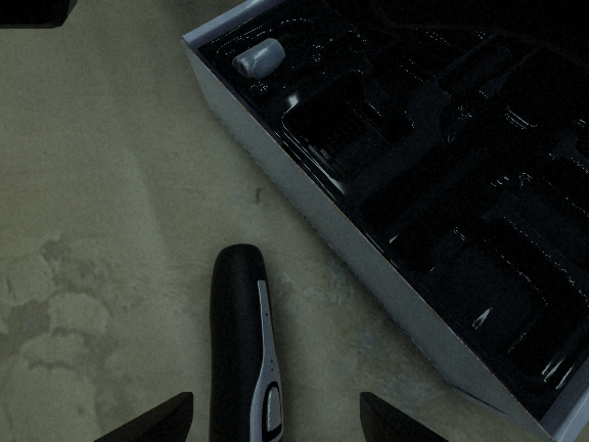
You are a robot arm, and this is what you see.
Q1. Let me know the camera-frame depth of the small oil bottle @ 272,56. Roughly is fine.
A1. 16cm

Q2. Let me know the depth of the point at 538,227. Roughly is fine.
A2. 15cm

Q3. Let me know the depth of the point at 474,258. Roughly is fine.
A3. 15cm

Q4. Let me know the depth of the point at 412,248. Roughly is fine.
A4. 16cm

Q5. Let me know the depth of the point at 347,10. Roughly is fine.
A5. 21cm

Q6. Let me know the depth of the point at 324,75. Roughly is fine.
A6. 16cm

